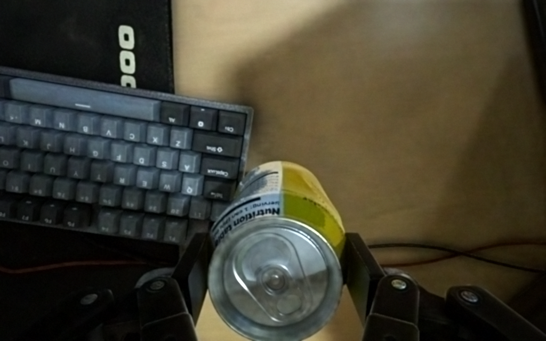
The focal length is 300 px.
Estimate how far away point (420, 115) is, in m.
0.274
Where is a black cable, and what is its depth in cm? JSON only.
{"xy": [375, 246], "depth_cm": 29.8}
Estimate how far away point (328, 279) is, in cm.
12.3
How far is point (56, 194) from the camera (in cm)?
24.9
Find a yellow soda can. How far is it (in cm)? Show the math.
Location: (274, 257)
Edges: (207, 251), (348, 251)
Size in pixels = 348 - 207 = 141 px
Actual size ≈ 5.9 cm
Distance from the camera = focal length × actual size / size in pixels = 300 × 5.9 / 141 = 12.6 cm
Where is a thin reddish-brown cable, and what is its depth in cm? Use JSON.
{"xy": [81, 262], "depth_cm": 28.9}
